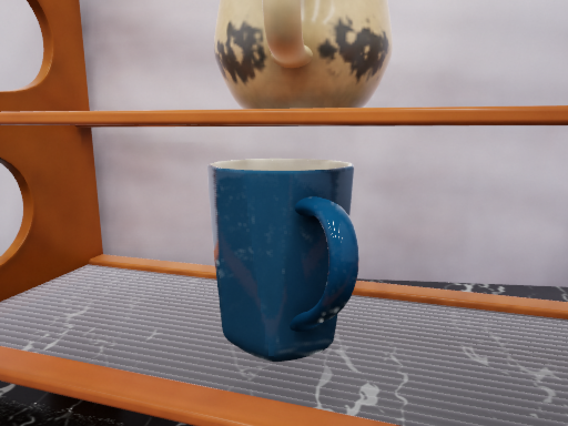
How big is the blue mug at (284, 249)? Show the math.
Real size ≈ 13.0 cm
Opposite edges: (279, 158), (292, 360)
Size in pixels = √((292 - 279)² + (360 - 158)²) = 202 px
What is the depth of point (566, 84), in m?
0.359
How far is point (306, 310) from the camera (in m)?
0.222
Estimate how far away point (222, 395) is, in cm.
19.7
